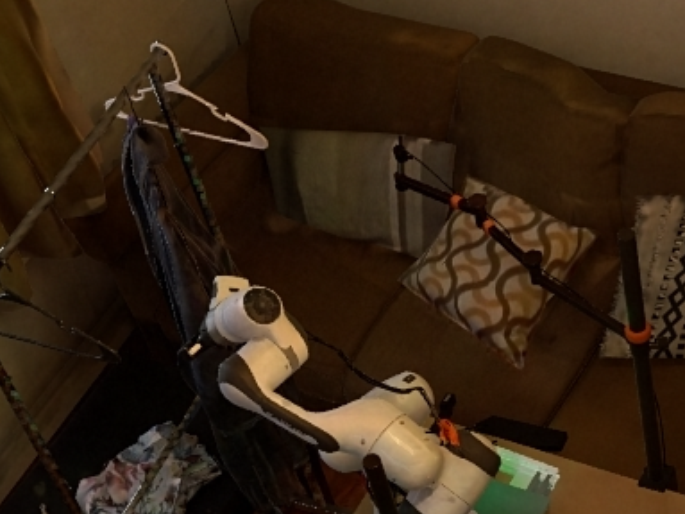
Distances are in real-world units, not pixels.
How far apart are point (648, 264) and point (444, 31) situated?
0.928 meters

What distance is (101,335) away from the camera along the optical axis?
509.7 centimetres

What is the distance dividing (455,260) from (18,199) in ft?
3.662

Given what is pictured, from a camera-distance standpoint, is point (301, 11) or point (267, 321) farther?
point (301, 11)

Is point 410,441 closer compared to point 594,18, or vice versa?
point 410,441

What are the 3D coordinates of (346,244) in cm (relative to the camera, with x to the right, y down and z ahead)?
(0.9, -3.4, 462.0)

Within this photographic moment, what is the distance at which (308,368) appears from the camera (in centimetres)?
433.7

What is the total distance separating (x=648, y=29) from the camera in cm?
450.9

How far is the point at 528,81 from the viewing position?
14.087 ft

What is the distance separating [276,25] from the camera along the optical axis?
4.691 metres

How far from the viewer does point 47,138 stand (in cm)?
428.9

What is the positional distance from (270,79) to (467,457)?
2.042m

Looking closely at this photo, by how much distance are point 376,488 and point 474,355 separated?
151.7 cm

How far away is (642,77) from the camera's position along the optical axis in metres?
4.640

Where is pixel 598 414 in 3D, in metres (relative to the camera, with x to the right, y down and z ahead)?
(0.612, 0.378, 4.041)

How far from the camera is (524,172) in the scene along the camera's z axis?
435.8cm
